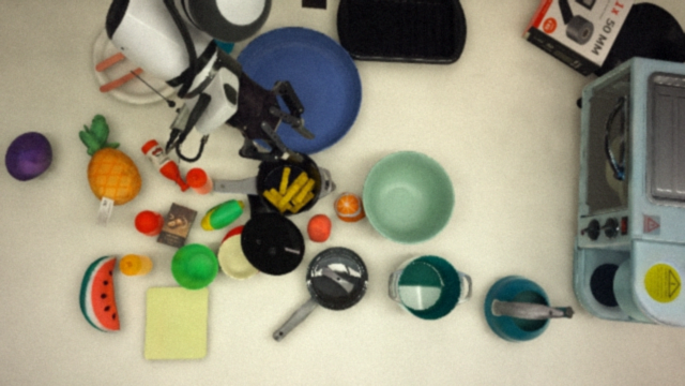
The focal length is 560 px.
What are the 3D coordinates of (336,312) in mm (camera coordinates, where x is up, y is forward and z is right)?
(-221, 1046, -11)

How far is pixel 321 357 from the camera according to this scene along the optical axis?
3.386 ft

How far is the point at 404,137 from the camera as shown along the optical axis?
3.628 ft

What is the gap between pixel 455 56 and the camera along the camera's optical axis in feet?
3.634

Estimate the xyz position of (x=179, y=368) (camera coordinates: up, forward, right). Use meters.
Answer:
(-0.311, 1.002, -0.290)

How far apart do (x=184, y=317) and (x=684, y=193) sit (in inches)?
34.78

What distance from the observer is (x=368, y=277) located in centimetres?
106.1

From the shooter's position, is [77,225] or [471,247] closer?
[77,225]

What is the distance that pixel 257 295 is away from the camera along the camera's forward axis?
3.392 ft

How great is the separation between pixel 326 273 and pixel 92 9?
667mm

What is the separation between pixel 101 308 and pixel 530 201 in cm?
81.8

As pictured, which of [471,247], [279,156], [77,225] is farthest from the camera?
[471,247]

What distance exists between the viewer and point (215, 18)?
2.162 ft

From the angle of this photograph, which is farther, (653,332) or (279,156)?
(653,332)

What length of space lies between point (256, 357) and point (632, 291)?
64.5 cm

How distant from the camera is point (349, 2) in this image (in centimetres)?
112.4

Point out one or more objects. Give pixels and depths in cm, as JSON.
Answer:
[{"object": "green cup", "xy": [192, 264], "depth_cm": 102.5}, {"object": "light blue toaster oven", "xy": [615, 246], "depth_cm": 99.6}, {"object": "toy pineapple", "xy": [109, 175], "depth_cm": 95.6}, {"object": "black pot", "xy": [262, 181], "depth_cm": 105.4}, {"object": "orange toy food", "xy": [348, 202], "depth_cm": 103.4}, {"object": "teal pot", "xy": [419, 280], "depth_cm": 106.9}]

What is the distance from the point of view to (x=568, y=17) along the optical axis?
1118 mm
